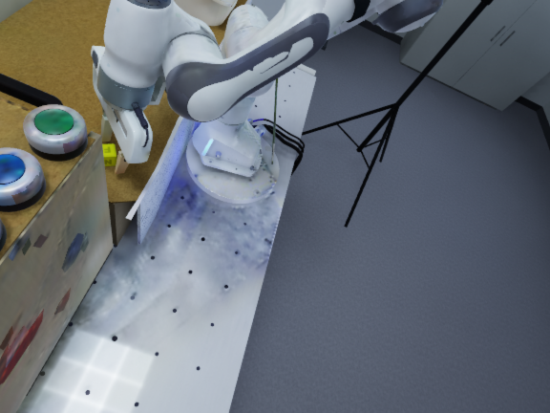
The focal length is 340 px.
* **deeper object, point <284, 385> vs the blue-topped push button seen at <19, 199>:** Point <284, 385>
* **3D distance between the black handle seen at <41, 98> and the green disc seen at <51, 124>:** 178 millimetres
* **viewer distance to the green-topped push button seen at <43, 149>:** 410 millimetres
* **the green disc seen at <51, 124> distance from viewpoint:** 411 millimetres
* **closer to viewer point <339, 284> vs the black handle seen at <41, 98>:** The black handle seen at <41, 98>
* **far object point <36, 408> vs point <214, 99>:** Point <36, 408>
